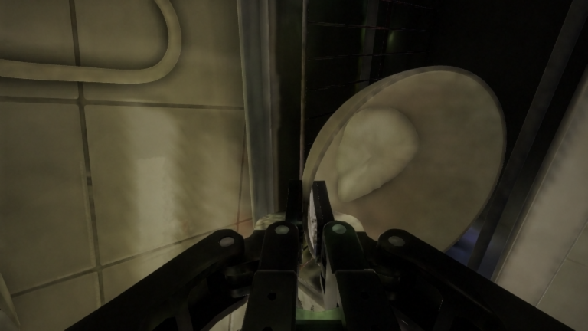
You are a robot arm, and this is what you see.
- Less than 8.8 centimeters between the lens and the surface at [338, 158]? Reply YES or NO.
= NO
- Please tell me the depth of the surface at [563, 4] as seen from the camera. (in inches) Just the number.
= 8.2
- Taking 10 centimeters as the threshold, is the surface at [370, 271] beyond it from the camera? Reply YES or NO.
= NO
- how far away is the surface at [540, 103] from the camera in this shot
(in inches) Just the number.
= 6.1
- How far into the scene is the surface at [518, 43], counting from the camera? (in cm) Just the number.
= 23.2
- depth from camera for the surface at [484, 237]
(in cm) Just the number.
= 20.0
